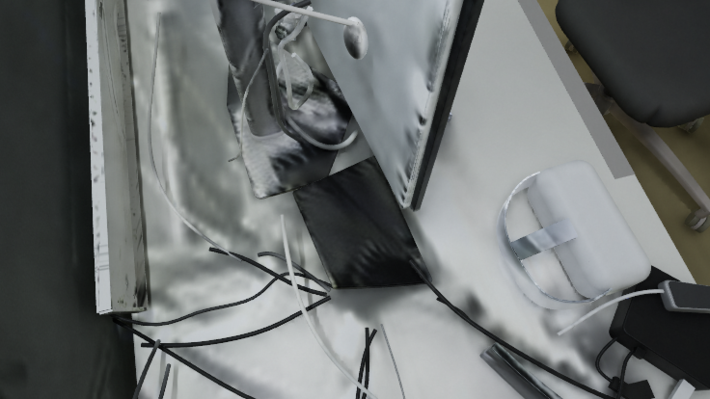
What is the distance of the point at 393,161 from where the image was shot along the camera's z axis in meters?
0.580

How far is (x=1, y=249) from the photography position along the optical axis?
44.6 centimetres

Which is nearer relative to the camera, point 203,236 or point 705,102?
point 203,236

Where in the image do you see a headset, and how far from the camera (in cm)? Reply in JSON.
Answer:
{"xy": [609, 240], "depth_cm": 62.1}

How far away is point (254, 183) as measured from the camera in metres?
0.731

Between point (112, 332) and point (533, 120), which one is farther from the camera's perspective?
point (533, 120)

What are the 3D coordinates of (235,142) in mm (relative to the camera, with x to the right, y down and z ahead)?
(-188, -90, 769)

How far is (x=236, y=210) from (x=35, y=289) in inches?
11.23

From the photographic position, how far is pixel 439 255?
694 mm

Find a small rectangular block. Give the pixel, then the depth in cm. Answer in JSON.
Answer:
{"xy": [703, 299], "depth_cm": 61.0}

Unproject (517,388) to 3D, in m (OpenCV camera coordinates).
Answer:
(0.203, 0.237, 0.609)

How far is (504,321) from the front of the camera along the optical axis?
65.6cm

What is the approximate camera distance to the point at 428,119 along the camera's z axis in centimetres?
44.0

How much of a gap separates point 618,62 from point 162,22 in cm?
103.9

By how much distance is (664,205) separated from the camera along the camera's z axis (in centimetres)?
151.7

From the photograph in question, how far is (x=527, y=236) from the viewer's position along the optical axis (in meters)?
0.647

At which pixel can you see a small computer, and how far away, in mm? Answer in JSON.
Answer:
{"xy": [683, 357], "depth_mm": 600}

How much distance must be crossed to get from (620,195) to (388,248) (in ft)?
1.201

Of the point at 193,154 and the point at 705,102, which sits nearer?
the point at 193,154

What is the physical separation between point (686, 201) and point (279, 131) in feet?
4.573
